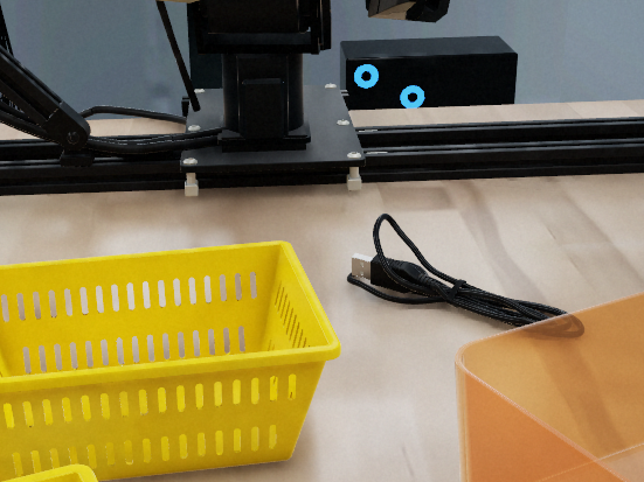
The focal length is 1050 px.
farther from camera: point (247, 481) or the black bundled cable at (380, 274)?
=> black bundled cable at (380, 274)
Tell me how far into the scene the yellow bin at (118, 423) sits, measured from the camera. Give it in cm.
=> 39.7
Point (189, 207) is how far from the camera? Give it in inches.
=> 27.8
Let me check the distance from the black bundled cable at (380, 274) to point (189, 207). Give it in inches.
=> 7.4
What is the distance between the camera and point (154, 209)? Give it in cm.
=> 70.2
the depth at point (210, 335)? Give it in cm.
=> 53.2
